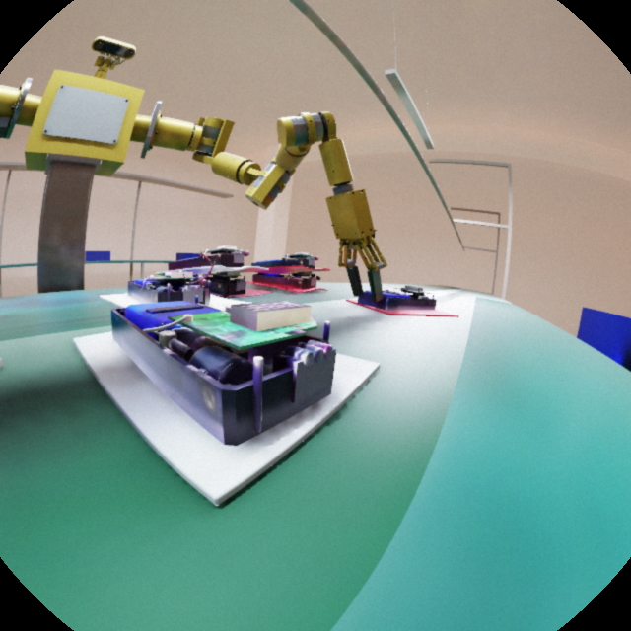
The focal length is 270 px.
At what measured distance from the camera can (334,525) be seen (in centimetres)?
7.4

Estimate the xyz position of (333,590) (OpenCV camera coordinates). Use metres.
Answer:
(0.005, 0.077, 0.049)

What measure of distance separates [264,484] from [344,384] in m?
0.10

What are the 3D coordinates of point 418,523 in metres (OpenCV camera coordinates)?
(0.037, 0.075, 0.074)

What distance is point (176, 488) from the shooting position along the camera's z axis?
80mm

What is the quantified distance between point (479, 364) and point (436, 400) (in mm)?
130

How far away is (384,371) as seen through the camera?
0.23m

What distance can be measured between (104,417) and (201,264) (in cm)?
52.8

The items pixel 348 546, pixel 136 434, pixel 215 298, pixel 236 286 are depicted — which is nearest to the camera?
pixel 348 546

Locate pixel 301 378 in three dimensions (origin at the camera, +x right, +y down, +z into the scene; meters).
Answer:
(-0.007, 0.031, 0.134)

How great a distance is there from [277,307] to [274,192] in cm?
62.7

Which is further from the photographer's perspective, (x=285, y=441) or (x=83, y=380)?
(x=83, y=380)

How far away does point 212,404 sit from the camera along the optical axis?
0.11 m

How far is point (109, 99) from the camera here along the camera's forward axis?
1.407 feet

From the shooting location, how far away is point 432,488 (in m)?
0.09

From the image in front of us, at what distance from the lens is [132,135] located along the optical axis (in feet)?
1.89

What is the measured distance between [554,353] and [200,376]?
500mm

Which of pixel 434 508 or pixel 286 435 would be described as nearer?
pixel 434 508

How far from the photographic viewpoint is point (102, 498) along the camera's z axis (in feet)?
0.20

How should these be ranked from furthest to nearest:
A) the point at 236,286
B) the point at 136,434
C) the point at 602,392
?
the point at 236,286
the point at 602,392
the point at 136,434

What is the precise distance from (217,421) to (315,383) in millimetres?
58

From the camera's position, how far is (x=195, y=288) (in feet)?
1.27

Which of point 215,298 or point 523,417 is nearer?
point 523,417
